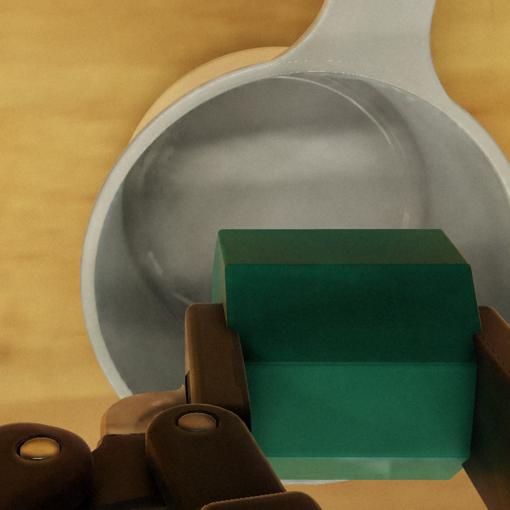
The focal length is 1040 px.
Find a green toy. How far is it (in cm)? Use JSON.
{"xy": [345, 376], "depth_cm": 15.1}
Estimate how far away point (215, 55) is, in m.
0.247
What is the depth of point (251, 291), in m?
0.156
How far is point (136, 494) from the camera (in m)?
0.117
